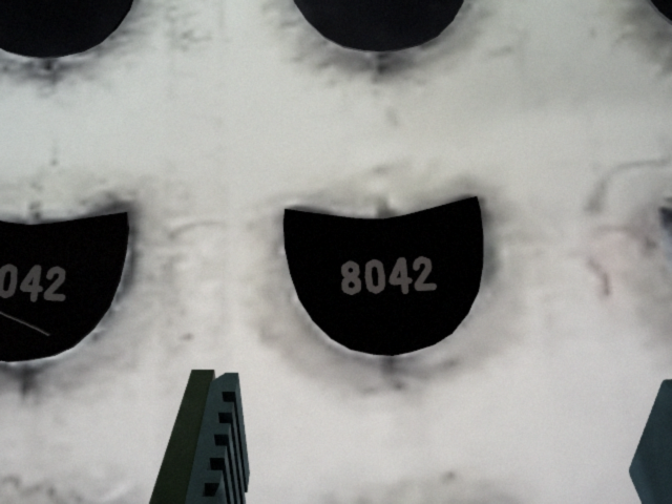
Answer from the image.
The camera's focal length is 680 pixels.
In this picture, how far from the camera is point (192, 215)? Roughly is fine.
Answer: 18 centimeters
So how far is point (443, 233) from point (602, 270)? Roughly is fine.
Answer: 4 centimeters
depth from camera for point (83, 397)
Roughly is fine.
Answer: 17 centimeters
whats closer to the camera point (122, 335) or point (205, 372)
Answer: Point (205, 372)
